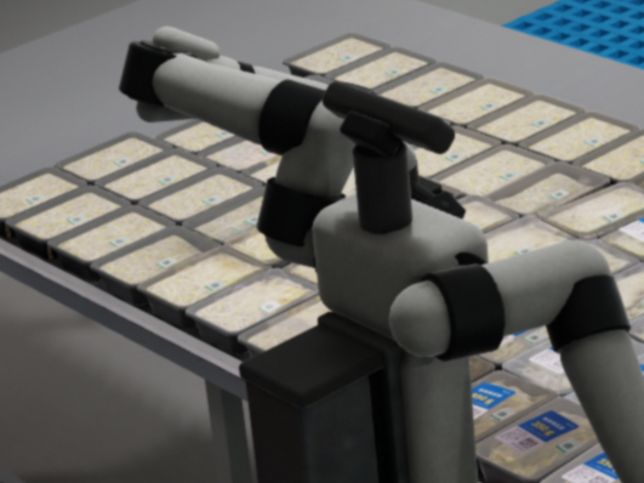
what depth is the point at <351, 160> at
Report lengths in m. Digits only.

2.67

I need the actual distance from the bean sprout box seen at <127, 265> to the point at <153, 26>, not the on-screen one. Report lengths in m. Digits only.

1.16

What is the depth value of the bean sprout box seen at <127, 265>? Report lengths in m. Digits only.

3.65

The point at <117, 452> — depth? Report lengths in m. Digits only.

4.78

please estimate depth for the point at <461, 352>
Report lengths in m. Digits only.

2.47

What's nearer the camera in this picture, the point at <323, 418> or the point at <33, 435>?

point at <323, 418>

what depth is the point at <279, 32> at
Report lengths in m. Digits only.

4.61

